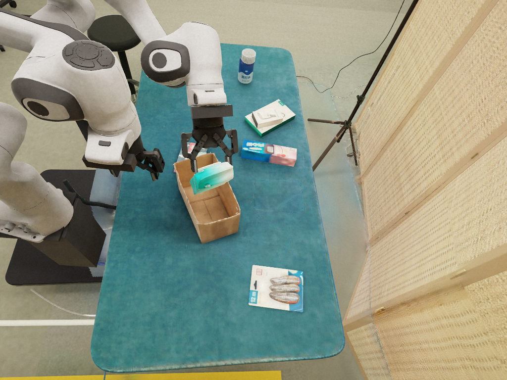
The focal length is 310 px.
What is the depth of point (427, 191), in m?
1.368
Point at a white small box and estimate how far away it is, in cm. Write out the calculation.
Pixel: (270, 118)
Opposite edges: (253, 120), (281, 114)
Size in the image = sqrt((281 - 253)^2 + (120 - 114)^2) = 29 px
Real size ≈ 11.5 cm
Depth = focal length * real size / size in the image = 310 * 11.5 / 29 = 122.9 cm
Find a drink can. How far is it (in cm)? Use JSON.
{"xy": [245, 73], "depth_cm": 135.5}
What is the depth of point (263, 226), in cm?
105.6
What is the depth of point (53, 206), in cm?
91.3
